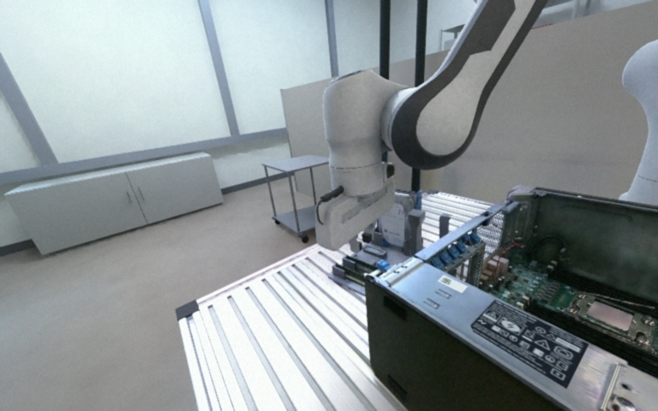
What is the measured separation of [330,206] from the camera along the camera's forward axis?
374mm

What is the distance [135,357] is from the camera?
46.65 inches

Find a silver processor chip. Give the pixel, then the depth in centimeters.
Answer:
[595, 314], 37.0 centimeters

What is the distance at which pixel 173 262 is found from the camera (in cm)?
194.5

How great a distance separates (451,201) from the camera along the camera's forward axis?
2.887 ft

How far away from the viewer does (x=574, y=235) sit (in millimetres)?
450

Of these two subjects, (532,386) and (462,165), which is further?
(462,165)

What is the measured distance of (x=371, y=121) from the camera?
0.356m

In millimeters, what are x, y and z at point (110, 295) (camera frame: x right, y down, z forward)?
(-1445, 599, 1640)

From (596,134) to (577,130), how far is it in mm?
58

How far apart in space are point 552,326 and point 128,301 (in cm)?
205.6

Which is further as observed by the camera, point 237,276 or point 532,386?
point 237,276

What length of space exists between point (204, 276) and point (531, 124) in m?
2.078

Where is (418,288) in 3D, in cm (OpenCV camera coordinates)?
(9.7, 8.9, 26.7)

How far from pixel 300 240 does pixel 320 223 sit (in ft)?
5.655

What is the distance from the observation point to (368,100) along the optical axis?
346 millimetres

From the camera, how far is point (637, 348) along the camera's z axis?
0.321 metres
